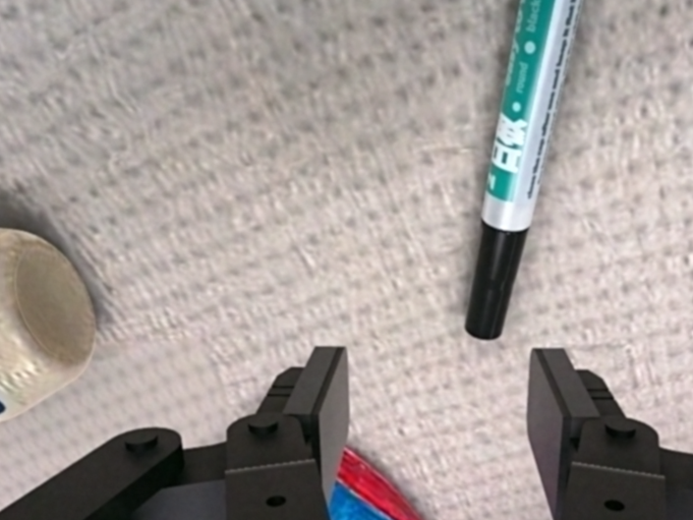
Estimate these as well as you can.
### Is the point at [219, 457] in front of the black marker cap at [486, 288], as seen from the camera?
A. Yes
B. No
A. Yes

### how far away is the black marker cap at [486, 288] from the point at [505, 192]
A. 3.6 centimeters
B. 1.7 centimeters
A. 3.6 centimeters

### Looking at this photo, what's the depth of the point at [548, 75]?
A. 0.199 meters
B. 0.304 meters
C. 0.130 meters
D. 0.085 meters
A. 0.199 meters

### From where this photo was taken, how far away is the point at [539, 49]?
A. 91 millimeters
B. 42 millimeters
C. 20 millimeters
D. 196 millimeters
D. 196 millimeters

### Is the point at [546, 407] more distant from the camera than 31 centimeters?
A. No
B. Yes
A. No

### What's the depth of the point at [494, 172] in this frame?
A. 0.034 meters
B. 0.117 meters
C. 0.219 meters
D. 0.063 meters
C. 0.219 meters

